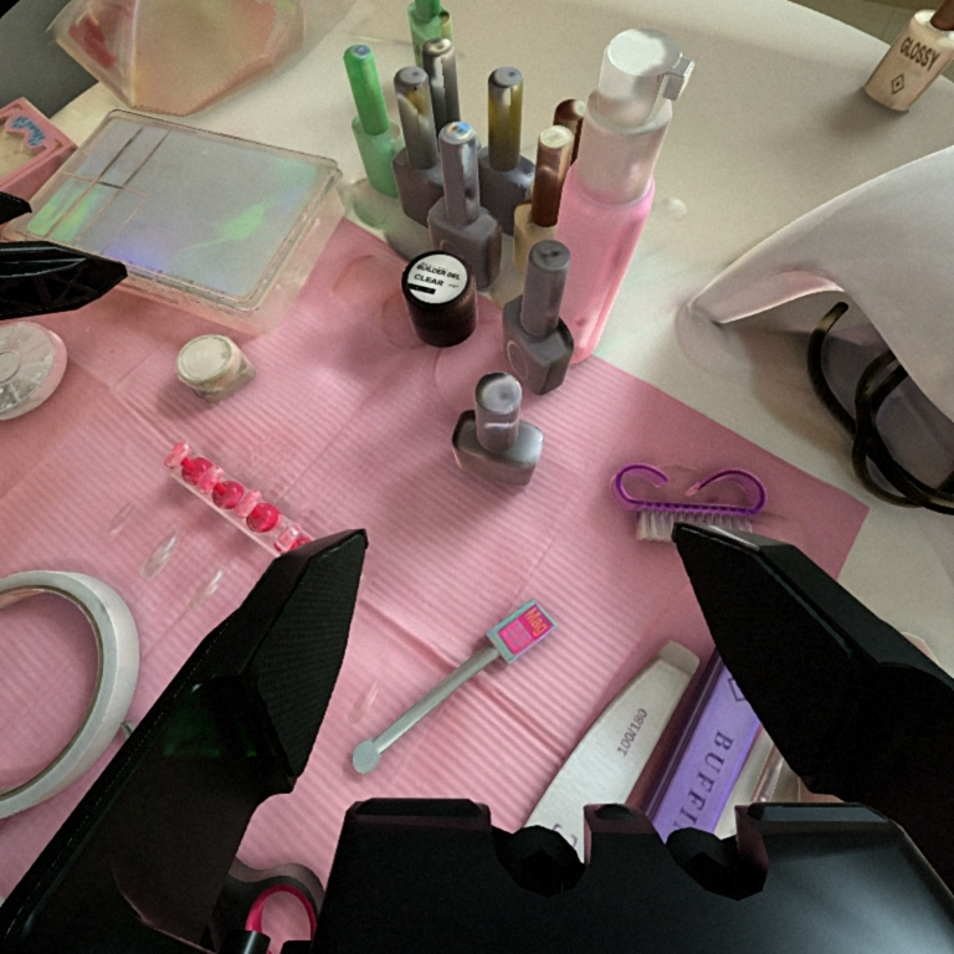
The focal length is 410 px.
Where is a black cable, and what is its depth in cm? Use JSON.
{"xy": [896, 478], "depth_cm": 16.9}
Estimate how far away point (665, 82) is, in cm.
10.9
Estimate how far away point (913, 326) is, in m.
0.127
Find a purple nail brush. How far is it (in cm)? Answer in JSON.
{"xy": [650, 523], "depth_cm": 17.7}
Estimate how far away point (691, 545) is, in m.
0.095
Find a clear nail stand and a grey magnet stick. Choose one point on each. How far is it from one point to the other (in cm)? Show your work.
Clear nail stand: at (250, 519), depth ≈ 18.3 cm
Grey magnet stick: at (508, 645), depth ≈ 16.9 cm
Gap across the image ≈ 12.6 cm
Depth gap = 18.3 - 16.9 = 1.4 cm
Straight-line distance = √(gap across the image² + depth gap²) = √(12.6² + 1.4²) = 12.7 cm
